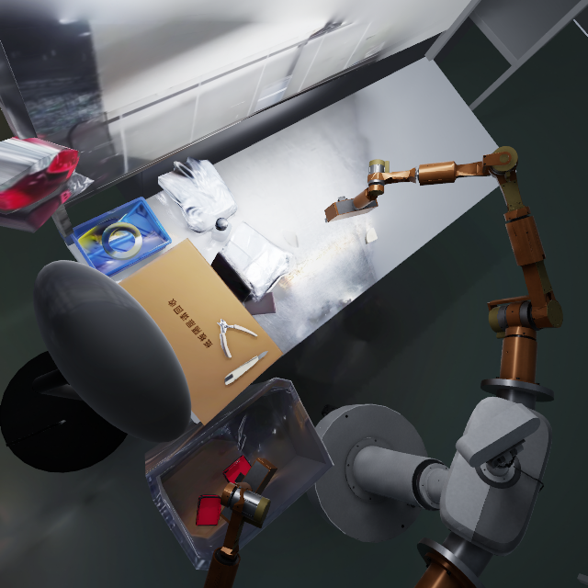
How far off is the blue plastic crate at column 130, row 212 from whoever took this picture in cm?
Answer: ~139 cm
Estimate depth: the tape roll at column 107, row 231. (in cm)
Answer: ~135 cm
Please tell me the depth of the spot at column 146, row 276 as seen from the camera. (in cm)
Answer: ~133 cm
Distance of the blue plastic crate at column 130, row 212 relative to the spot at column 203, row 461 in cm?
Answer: ~90 cm
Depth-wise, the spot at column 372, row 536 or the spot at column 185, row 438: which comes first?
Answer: The spot at column 185, row 438
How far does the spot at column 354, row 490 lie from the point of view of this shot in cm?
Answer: ~176 cm
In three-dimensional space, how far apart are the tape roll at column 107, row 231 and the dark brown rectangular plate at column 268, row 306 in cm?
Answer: ~56 cm
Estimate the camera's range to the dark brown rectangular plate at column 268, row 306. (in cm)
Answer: ~148 cm
